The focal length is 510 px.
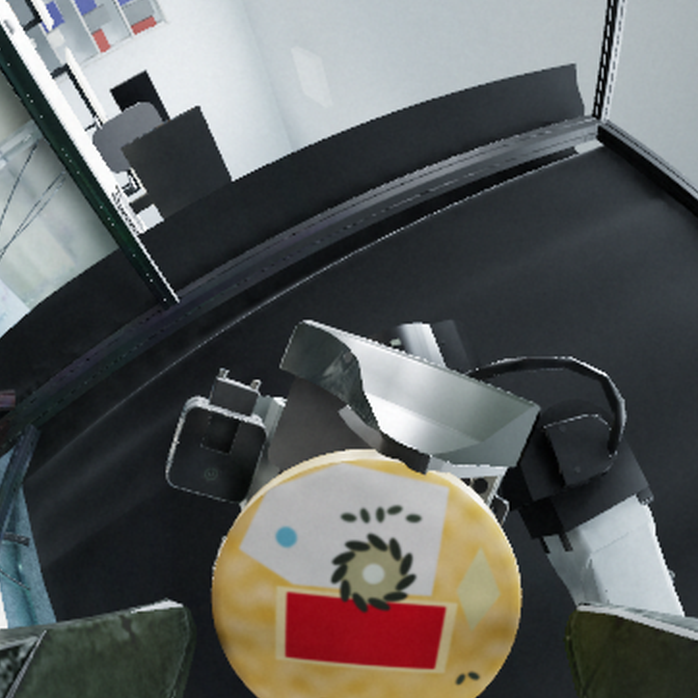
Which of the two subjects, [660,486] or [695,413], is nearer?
[660,486]

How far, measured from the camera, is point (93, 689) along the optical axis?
0.06m

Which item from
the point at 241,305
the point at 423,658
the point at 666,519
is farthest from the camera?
the point at 241,305

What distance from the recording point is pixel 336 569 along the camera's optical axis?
9.7cm

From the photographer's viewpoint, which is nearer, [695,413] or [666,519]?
[666,519]

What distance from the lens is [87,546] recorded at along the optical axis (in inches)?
36.35

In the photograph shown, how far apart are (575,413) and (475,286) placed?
0.95 meters

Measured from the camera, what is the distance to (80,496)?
107.6cm

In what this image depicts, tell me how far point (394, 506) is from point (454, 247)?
49.07 inches

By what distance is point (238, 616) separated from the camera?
0.10 meters

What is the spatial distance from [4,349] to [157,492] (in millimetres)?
692

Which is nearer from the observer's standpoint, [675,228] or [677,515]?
[677,515]

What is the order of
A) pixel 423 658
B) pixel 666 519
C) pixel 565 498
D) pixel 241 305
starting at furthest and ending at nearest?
1. pixel 241 305
2. pixel 666 519
3. pixel 565 498
4. pixel 423 658

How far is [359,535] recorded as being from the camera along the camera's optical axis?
0.319 ft

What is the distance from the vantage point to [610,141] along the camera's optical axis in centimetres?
140.8

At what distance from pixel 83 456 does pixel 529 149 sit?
58.67 inches

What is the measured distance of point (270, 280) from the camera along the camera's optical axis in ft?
4.94

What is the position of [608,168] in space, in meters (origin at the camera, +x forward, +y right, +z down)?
(1.369, 0.750, -0.587)

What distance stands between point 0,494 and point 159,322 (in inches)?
23.12

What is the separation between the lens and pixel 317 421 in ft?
0.68

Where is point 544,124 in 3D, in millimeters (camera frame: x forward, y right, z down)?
(1487, 597, -756)

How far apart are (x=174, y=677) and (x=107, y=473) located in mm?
1164

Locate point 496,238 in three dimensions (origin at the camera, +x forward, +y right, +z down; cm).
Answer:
(127.8, 36.9, -29.8)
